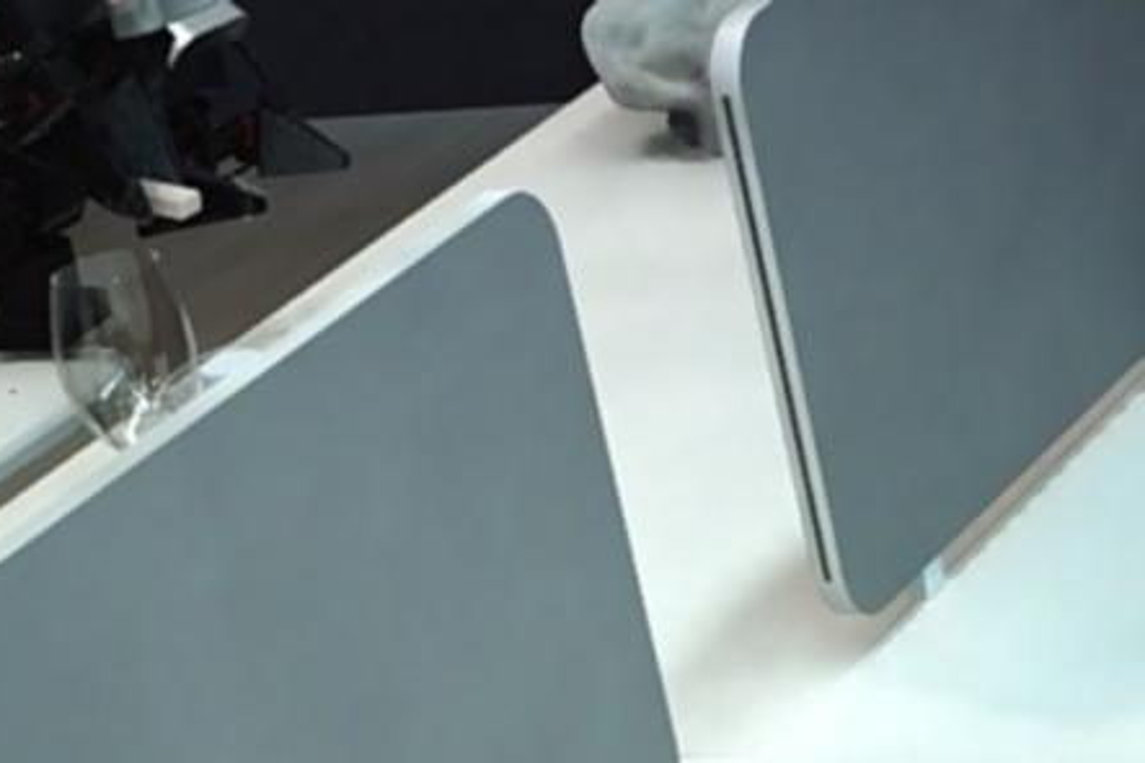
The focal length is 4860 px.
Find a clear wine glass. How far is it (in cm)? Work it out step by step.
Pixel: (115, 389)
Edges: (56, 369), (191, 325)
Apparent size = sqrt((191 - 56)**2 + (369 - 325)**2) = 142 px
True size ~ 7.9 cm
Distance from the camera = focal length * true size / apparent size = 4860 * 7.9 / 142 = 270.4 cm
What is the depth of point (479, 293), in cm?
214.3
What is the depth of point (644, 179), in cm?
337.0
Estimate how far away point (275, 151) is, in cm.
318.6
